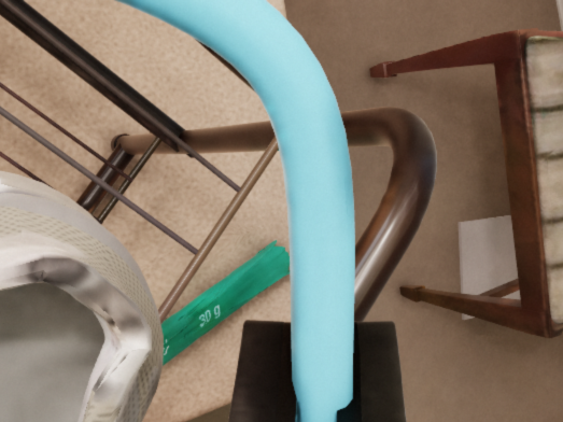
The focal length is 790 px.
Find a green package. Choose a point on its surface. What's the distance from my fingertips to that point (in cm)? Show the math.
Where the fingertips would meet: at (321, 378), depth ≈ 9.9 cm
Green package: at (213, 299), depth ≈ 62.8 cm
Forward = object depth - fingertip depth = 62.8 - 9.9 = 52.9 cm
Right of the fingertips ≈ -9.3 cm
Down from the fingertips ≈ 1.8 cm
Straight-line distance = sqrt(forward^2 + right^2 + down^2) = sqrt(52.9^2 + (-9.3)^2 + 1.8^2) = 53.7 cm
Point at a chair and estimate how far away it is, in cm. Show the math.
Pixel: (550, 129)
Edges: (510, 31), (552, 337)
Span in the image = sqrt((552 - 510)^2 + (337 - 31)^2) = 309 px
Physical span ≈ 50.3 cm
Depth = focal length * physical span / span in the image = 790 * 50.3 / 309 = 128.6 cm
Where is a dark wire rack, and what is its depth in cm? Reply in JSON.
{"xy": [252, 136], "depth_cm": 37.3}
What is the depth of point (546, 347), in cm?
193.3
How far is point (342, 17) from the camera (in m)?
1.56
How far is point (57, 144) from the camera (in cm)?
57.6
